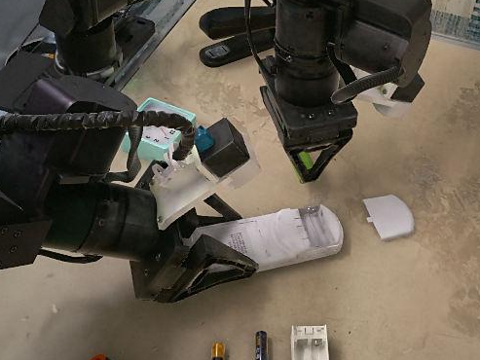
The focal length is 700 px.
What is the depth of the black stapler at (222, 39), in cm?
82.3
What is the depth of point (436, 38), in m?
0.926
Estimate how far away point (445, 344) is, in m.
0.591
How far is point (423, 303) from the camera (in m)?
0.620
